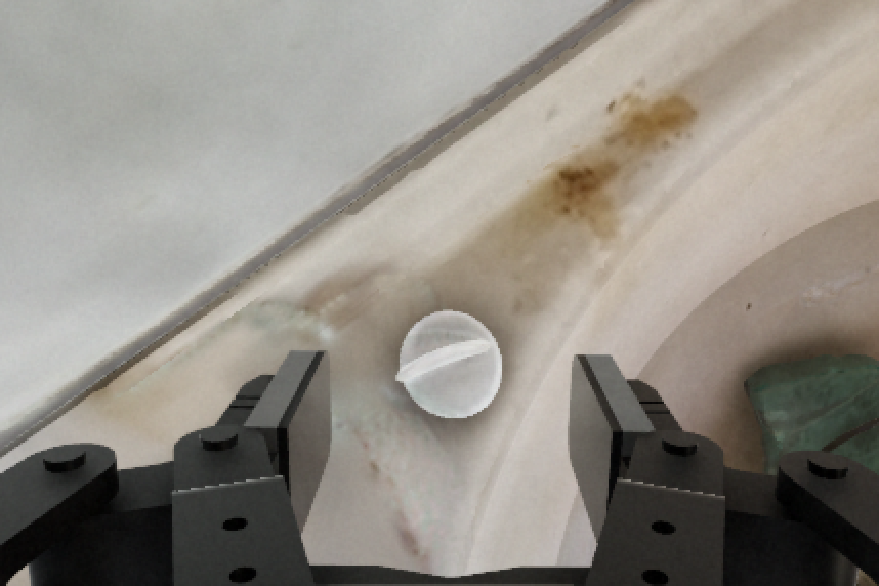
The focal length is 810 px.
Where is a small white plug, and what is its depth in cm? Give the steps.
Location: (441, 359)
Edge pixels: (413, 327), (489, 403)
Apparent size = sqrt((489 - 413)**2 + (403 - 327)**2) = 107 px
Real size ~ 2.5 cm
Depth = focal length * real size / apparent size = 810 * 2.5 / 107 = 18.9 cm
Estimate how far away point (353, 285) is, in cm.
19.8
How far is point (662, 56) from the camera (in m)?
0.21
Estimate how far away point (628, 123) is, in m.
0.21
